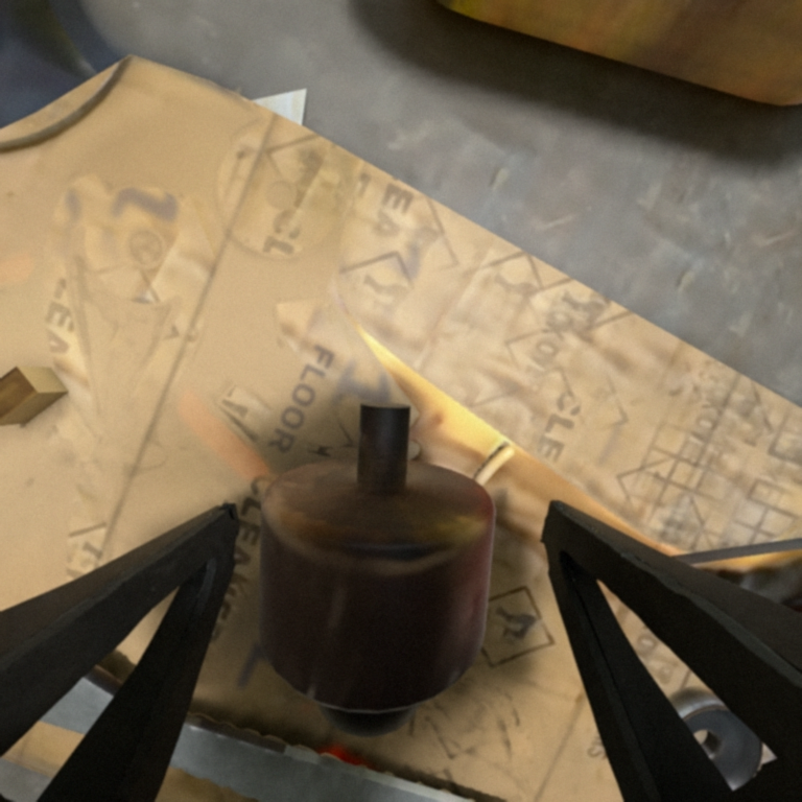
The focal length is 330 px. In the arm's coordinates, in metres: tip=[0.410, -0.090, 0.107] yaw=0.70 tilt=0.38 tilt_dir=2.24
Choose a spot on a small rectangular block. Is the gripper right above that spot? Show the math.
Small rectangular block: pixel (22, 388)
Going straight down, the gripper lands at: (390, 487)
Gap right in the picture ≈ -0.122 m
Gap up in the picture ≈ 0.039 m
Picture right, in the arm's axes = (cos(yaw), sin(yaw)) = (cos(0.70), sin(0.70)) = (0.765, 0.644)
Picture up, in the arm's axes = (-sin(yaw), cos(yaw)) = (-0.644, 0.765)
Move = gap right × picture right + gap up × picture up = -0.122 × (0.765, 0.644) + 0.039 × (-0.644, 0.765) = (-0.118, -0.049) m
New position = tip + move = (0.410, -0.090) + (-0.118, -0.049) = (0.292, -0.139) m
Distance to move = √((-0.118)² + (-0.049)²) = 0.128 m
Lined up (within 0.02 m)? 0.128 ≥ 0.02, so no
